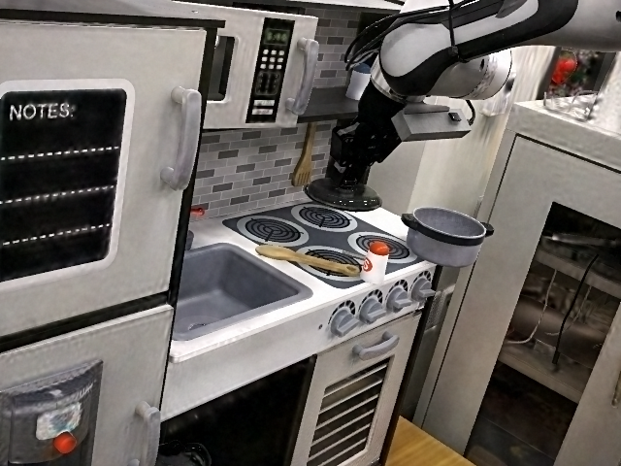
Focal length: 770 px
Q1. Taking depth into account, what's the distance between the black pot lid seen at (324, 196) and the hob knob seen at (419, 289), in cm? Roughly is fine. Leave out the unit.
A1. 24

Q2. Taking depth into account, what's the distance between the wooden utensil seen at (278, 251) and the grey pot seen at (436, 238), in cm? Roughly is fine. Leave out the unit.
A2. 26

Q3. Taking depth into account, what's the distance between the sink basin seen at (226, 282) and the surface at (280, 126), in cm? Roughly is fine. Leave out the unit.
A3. 26

